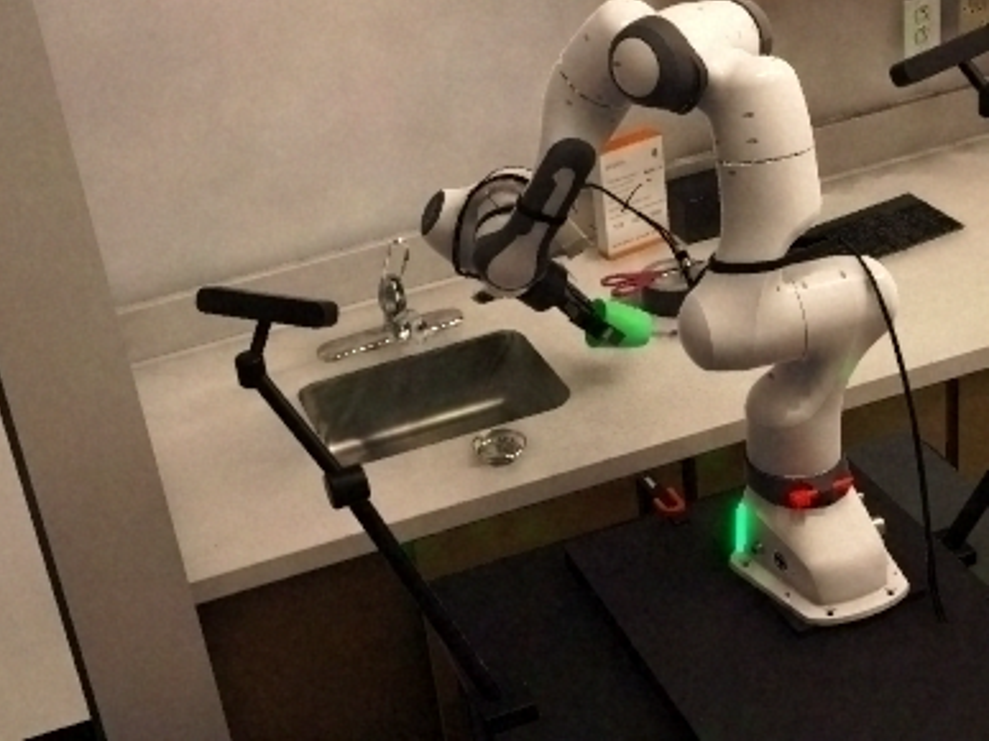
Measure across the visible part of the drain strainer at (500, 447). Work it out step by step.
Physical size ≈ 7.5 cm
Edges: (472, 447), (526, 447)
Size in pixels = 526 − 472 = 54 px
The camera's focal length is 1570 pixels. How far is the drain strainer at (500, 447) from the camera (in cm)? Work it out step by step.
Depth = focal length × physical size ÷ size in pixels = 1570 × 7.5 ÷ 54 = 218.1 cm
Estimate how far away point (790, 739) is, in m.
1.71
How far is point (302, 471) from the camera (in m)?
2.25
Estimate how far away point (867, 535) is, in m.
1.86
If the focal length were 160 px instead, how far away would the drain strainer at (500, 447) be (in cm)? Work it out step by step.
Depth = focal length × physical size ÷ size in pixels = 160 × 7.5 ÷ 54 = 22.2 cm
